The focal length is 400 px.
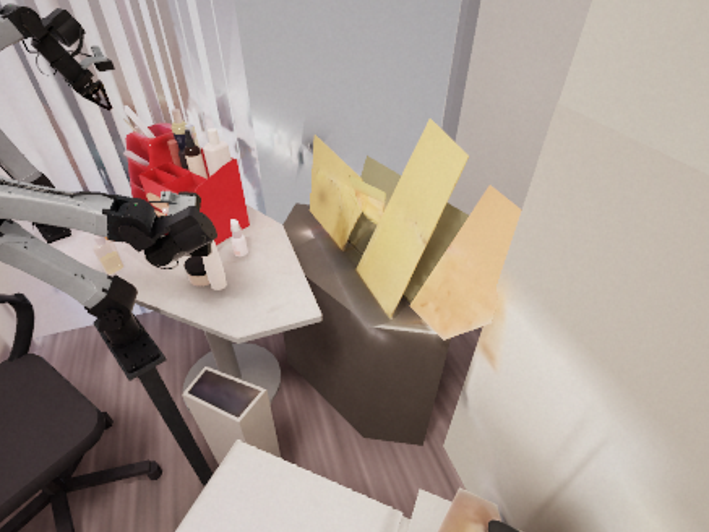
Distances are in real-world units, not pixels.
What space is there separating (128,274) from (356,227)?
69.8 centimetres

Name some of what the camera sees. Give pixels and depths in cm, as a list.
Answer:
- office chair [21,438]: 103.8 cm
- yellow-orange paper [372,211]: 125.5 cm
- white bottle [219,153]: 109.1 cm

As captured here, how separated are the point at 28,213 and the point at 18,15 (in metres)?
0.682

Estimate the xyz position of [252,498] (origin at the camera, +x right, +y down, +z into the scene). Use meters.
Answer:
(-0.214, 0.483, 0.824)

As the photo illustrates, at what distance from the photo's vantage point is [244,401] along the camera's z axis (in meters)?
0.990

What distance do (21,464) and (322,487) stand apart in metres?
0.762

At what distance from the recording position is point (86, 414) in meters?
1.092

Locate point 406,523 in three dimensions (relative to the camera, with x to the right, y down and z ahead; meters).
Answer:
(0.104, 0.527, 0.807)

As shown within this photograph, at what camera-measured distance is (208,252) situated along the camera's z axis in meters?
0.863

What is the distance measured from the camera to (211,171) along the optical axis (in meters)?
1.116

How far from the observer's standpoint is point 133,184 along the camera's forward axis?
126.2 centimetres

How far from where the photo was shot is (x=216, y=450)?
1.162 meters

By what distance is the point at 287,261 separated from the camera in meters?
1.146

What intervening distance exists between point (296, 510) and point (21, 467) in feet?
2.344

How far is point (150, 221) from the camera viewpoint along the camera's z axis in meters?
0.729

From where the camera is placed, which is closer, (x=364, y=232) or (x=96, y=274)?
(x=96, y=274)

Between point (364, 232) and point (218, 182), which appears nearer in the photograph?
point (218, 182)

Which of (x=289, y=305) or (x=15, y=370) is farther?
(x=15, y=370)
